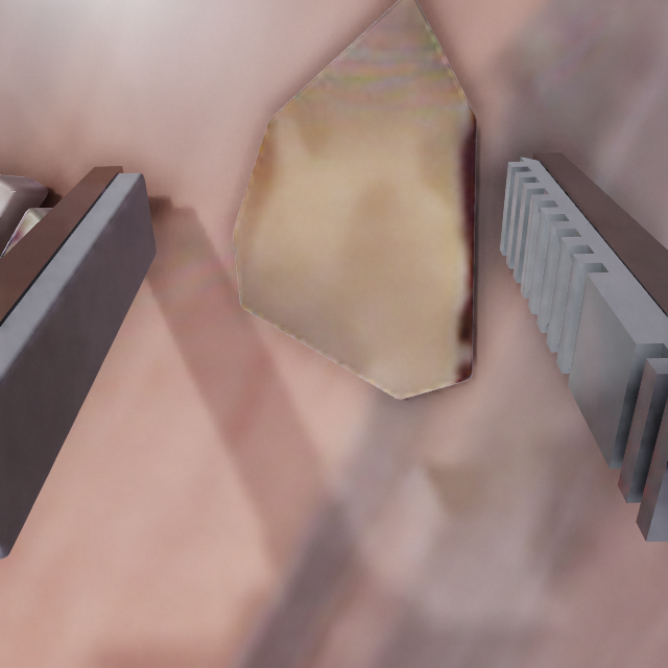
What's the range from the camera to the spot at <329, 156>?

10.0 cm.

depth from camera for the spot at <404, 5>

9.7 cm.

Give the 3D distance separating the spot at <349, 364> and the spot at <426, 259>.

1.9 cm.

